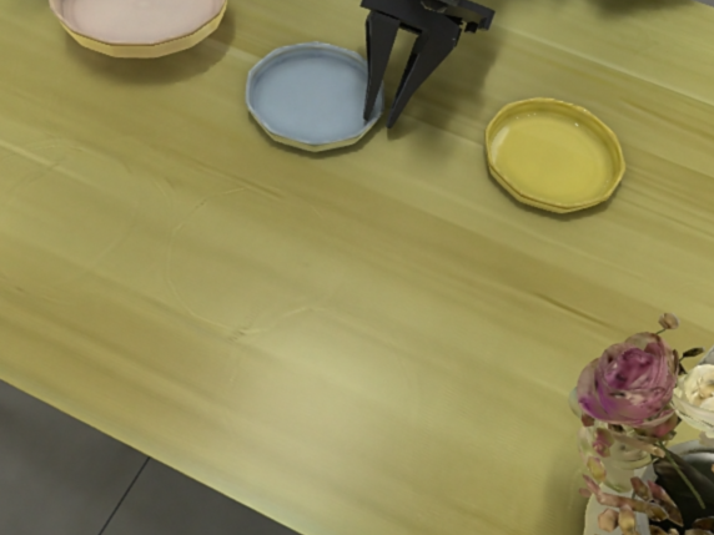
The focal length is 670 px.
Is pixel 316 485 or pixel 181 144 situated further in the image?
pixel 181 144

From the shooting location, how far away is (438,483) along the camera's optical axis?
1.272 feet

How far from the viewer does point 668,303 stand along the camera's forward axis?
462 millimetres

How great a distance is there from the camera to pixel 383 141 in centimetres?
52.0

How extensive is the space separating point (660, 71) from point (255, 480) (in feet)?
1.592

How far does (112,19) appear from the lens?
53.4 centimetres

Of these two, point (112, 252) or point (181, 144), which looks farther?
point (181, 144)

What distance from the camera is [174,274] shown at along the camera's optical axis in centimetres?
44.6

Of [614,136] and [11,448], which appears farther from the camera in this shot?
[11,448]

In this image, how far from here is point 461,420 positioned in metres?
0.408

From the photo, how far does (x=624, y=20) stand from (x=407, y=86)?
0.267m

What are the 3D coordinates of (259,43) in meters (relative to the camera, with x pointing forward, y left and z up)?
(0.567, 0.083, 0.190)

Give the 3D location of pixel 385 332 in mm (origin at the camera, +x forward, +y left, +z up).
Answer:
(435, -18, -43)

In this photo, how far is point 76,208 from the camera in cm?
46.7

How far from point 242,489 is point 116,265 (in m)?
0.174

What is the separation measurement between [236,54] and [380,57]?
0.144 metres

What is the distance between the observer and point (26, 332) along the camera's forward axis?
0.418 metres
